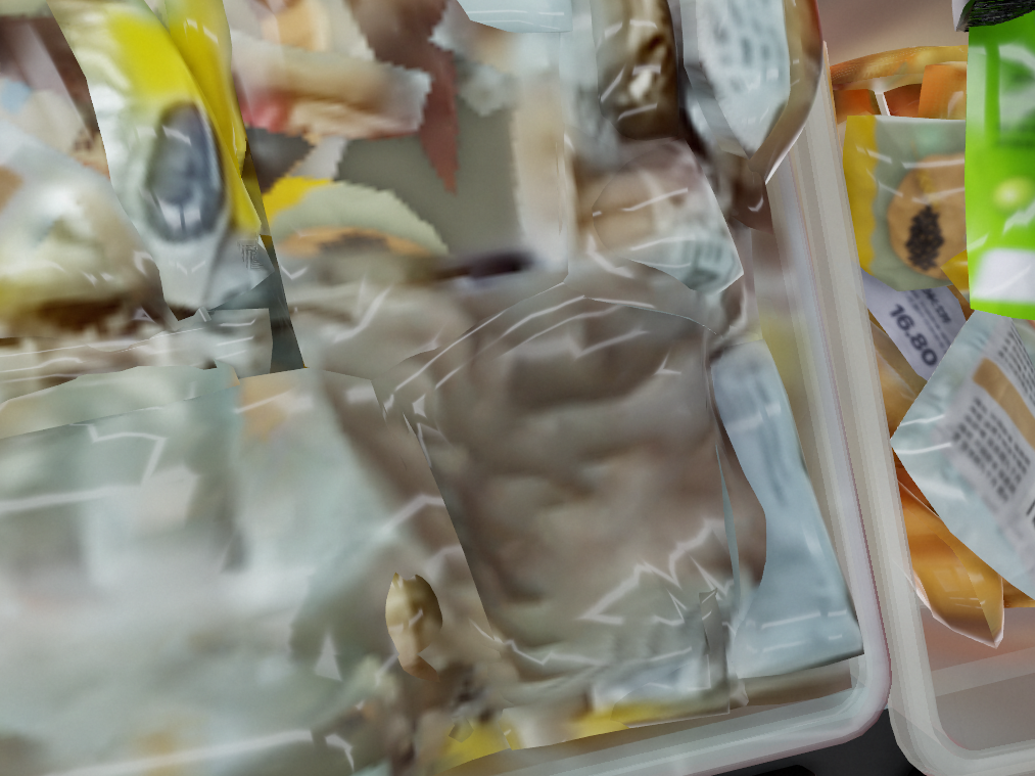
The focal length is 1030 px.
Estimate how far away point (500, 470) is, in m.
0.299
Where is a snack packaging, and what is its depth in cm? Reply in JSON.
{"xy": [444, 39], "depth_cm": 30.3}
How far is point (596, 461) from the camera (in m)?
0.306
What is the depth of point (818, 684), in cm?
31.6
